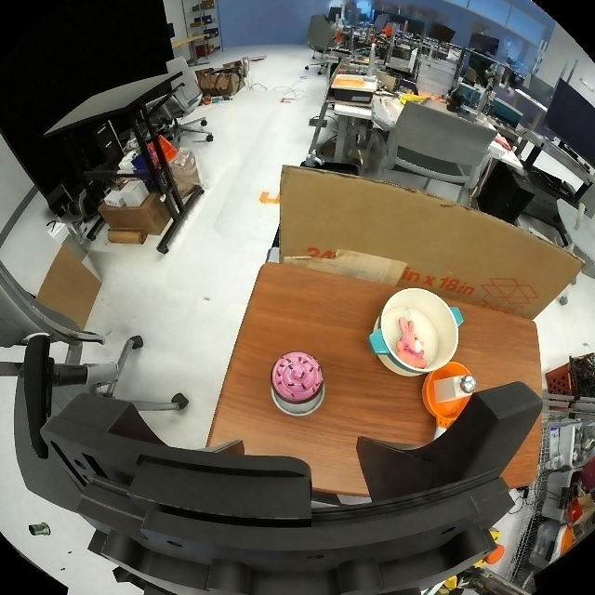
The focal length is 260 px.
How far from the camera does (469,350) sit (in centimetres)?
37.9

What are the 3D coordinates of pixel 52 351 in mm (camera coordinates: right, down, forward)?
(-1513, 336, 1081)

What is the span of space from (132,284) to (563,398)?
227.8 cm

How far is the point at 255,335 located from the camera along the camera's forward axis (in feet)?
1.288

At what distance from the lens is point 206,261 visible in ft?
4.447

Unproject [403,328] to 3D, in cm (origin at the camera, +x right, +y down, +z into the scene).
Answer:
(16.3, 4.8, 37.5)

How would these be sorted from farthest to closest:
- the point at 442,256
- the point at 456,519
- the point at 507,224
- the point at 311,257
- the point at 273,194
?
the point at 273,194, the point at 311,257, the point at 442,256, the point at 507,224, the point at 456,519

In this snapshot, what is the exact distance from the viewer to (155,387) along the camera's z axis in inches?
41.19

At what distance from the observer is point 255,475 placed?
1.36 inches

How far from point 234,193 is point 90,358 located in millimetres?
1348

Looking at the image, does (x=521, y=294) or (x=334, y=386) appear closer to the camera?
(x=334, y=386)

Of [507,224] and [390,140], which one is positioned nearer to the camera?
[507,224]

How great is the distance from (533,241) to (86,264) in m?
2.117

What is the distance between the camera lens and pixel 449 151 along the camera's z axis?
90.3 cm

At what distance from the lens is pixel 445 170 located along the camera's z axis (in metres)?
1.103

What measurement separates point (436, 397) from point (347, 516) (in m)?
0.384

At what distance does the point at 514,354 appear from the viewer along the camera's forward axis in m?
0.371

